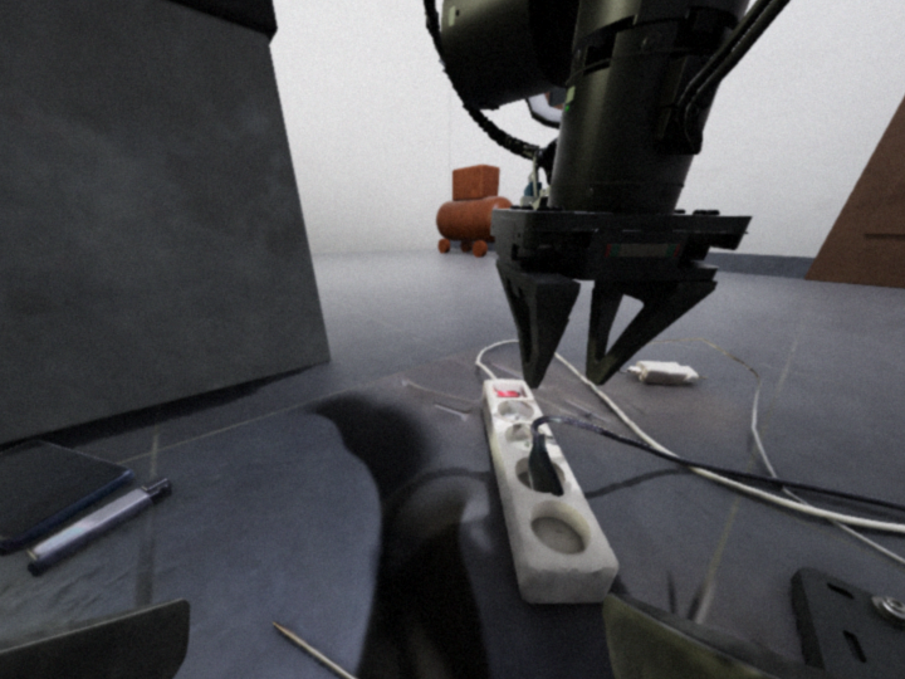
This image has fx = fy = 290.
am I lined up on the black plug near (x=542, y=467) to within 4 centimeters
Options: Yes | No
No
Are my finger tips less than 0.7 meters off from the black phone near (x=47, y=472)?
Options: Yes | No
Yes
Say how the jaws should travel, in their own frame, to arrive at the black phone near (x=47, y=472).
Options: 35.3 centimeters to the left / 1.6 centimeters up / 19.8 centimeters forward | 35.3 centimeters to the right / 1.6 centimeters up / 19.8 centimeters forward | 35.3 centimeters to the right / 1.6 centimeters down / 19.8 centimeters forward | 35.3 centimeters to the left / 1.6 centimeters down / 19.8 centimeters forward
35.3 centimeters to the left / 1.6 centimeters down / 19.8 centimeters forward
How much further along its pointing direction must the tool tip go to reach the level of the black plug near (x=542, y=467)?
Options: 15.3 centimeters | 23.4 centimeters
15.3 centimeters
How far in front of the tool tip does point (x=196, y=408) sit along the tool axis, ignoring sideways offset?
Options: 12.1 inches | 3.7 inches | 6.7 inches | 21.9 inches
12.1 inches
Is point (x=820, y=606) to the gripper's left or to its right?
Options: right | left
right
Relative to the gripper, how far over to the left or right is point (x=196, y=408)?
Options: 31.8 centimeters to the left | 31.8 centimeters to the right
31.8 centimeters to the left
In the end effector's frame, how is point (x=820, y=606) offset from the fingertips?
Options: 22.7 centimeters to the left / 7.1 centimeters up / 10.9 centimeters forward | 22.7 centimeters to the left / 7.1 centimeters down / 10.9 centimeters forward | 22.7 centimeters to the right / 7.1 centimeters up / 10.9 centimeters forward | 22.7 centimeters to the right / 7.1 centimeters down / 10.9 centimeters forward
22.7 centimeters to the right / 7.1 centimeters down / 10.9 centimeters forward
